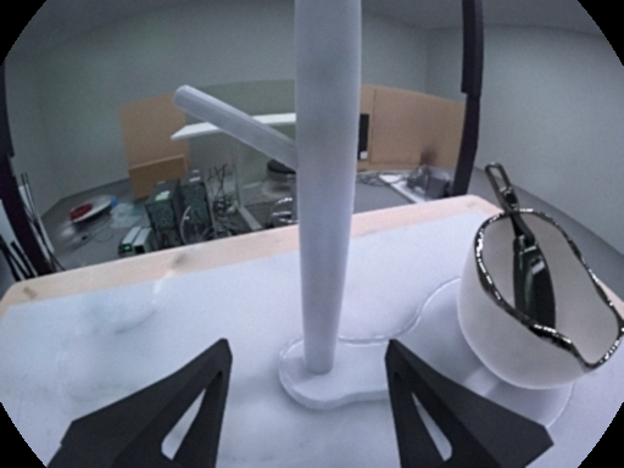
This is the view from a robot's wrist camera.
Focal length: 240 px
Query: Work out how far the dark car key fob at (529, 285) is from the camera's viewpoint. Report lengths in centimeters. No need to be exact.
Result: 11 centimeters, roughly.
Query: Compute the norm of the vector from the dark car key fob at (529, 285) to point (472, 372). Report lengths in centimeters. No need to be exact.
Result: Roughly 7 centimeters in a straight line.
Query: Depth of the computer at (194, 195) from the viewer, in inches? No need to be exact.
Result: Around 51 inches.
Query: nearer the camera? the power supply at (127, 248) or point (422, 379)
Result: I'd say point (422, 379).
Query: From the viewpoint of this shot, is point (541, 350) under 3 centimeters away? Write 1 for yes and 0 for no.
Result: 0
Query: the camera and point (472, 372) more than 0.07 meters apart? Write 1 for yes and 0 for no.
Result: 1
